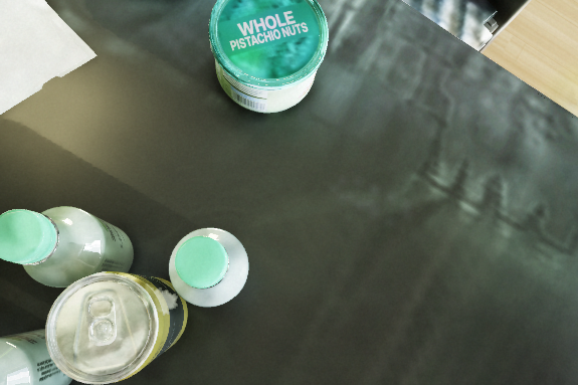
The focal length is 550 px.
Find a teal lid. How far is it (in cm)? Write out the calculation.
Position in the image: (261, 24)
Opposite edges: (208, 33), (328, 33)
Size in the image = 328 - 208 = 120 px
Physical size ≈ 8.8 cm
Depth = focal length × physical size / size in the image = 550 × 8.8 / 120 = 40.3 cm
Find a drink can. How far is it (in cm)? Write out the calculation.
Position in the image: (86, 329)
Opposite edges: (79, 279), (145, 365)
Size in the image = √((145 - 79)² + (365 - 279)²) = 108 px
Physical size ≈ 5.5 cm
Depth = focal length × physical size / size in the image = 550 × 5.5 / 108 = 28.0 cm
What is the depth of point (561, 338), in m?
0.459
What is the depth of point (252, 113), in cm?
45.9
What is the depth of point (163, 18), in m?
0.463
